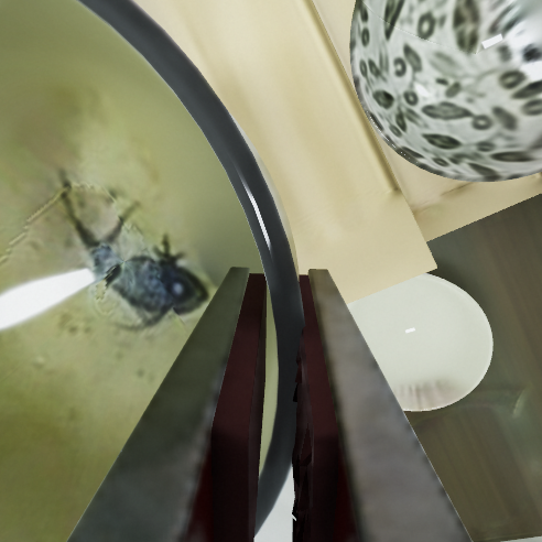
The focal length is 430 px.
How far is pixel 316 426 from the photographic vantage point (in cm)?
3.4

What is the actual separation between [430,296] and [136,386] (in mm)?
293

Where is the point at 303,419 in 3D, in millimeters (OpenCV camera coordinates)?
(3, 14, 40)

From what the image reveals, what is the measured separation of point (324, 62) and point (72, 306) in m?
0.139

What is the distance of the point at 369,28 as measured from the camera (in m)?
0.185

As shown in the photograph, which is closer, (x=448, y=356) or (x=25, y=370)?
(x=25, y=370)

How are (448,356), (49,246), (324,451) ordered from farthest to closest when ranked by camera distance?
(448,356) > (49,246) > (324,451)

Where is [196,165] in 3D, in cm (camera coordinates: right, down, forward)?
(-1.6, -2.2, 9.0)

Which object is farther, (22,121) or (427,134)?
(427,134)

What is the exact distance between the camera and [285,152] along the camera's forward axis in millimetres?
194

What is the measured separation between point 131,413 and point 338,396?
0.089 meters

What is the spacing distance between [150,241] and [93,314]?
0.090 feet

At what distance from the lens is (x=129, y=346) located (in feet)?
0.374

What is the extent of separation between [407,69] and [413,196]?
0.067m

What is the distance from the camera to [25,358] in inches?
4.57

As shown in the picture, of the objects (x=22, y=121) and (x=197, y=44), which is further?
(x=197, y=44)

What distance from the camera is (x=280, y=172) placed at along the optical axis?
197 millimetres

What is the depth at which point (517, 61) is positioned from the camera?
0.203 m

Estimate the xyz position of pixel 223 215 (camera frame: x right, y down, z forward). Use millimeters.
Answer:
(-10, -12, 92)

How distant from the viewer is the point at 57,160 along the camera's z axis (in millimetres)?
102

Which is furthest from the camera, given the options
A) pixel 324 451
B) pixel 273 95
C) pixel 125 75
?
pixel 273 95

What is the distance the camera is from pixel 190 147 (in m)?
0.088

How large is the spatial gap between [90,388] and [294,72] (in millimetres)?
148
